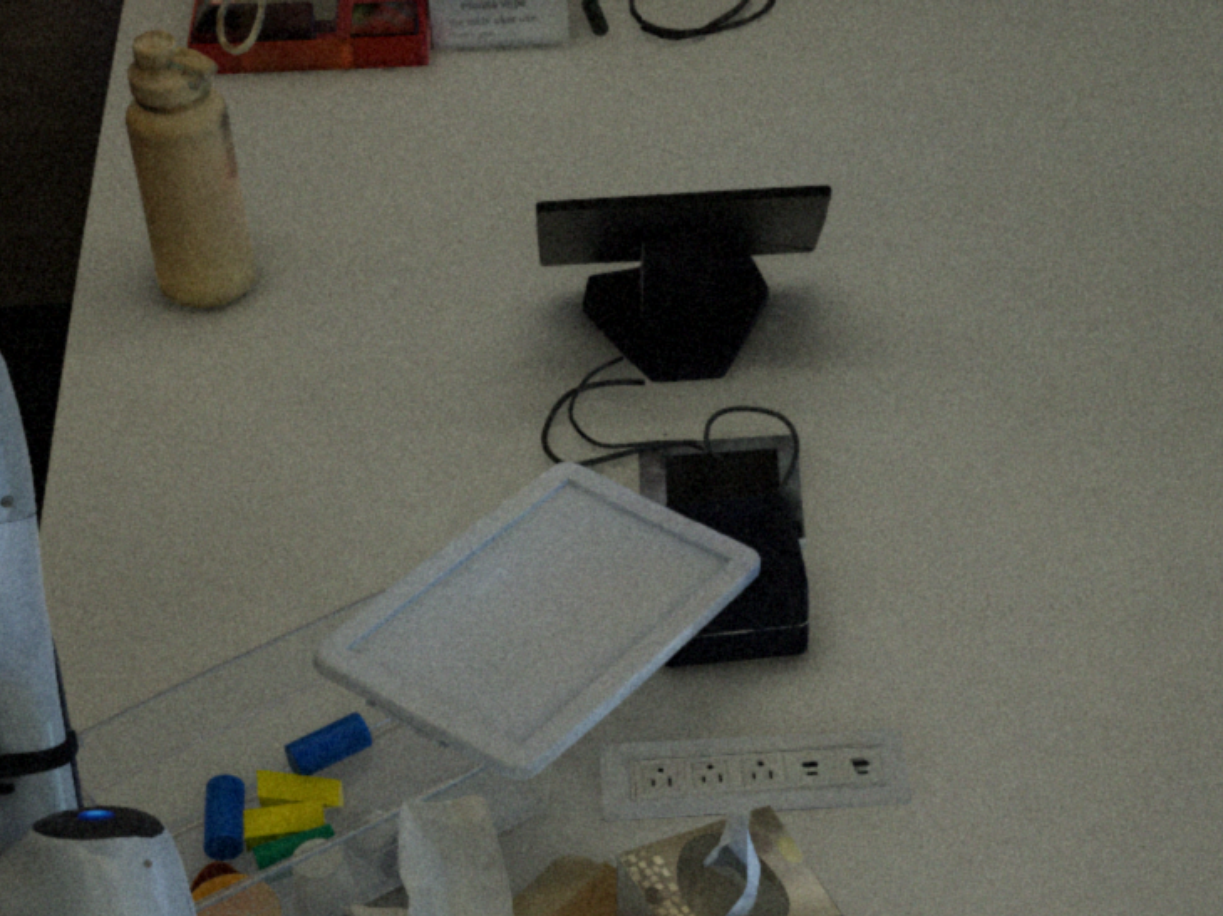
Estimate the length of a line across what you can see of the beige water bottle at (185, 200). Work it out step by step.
Physical size ~ 8.8 cm
Endpoints: (144, 208), (240, 190)
Apparent size = sqrt((240 - 144)**2 + (208 - 190)**2) = 98 px
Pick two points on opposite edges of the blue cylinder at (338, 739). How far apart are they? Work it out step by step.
Physical size ~ 6.7 cm
Endpoints: (288, 764), (367, 726)
Apparent size = sqrt((367 - 288)**2 + (764 - 726)**2) = 88 px
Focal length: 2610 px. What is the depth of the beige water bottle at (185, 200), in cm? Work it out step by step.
Depth = focal length * physical size / apparent size = 2610 * 8.8 / 98 = 234.4 cm
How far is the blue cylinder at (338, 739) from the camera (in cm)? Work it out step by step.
Depth = focal length * physical size / apparent size = 2610 * 6.7 / 88 = 198.7 cm
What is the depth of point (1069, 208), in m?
2.528
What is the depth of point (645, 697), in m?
2.064
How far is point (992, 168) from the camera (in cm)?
257.9
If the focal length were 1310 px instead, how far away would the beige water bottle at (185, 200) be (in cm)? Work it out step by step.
Depth = focal length * physical size / apparent size = 1310 * 8.8 / 98 = 117.6 cm
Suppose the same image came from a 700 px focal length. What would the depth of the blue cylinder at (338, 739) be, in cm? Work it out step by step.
Depth = focal length * physical size / apparent size = 700 * 6.7 / 88 = 53.3 cm
